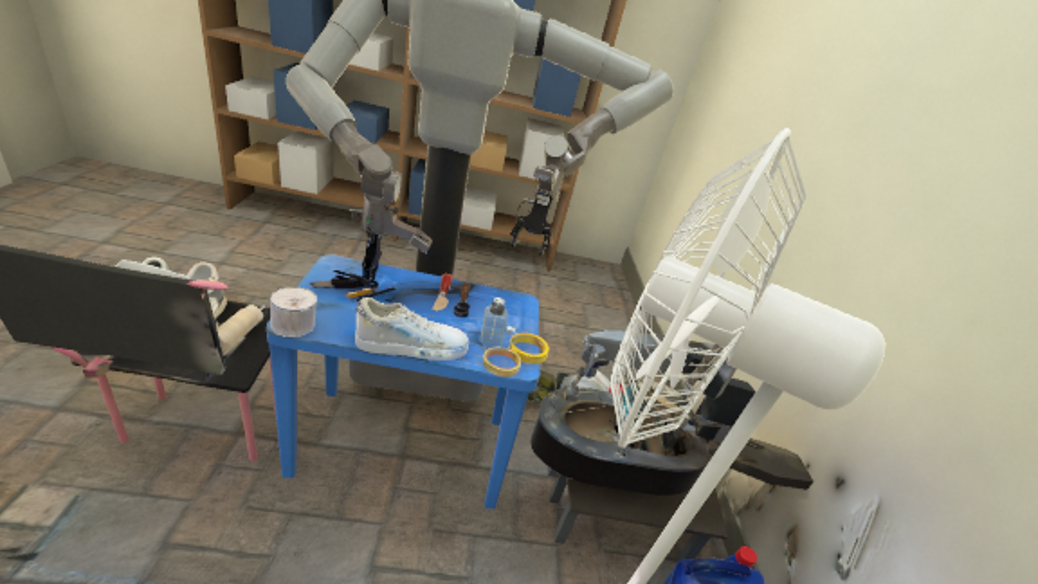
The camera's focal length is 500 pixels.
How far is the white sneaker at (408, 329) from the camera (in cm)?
113.7
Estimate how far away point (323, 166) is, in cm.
272.2
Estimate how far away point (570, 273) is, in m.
3.00
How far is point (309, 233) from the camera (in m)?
2.72
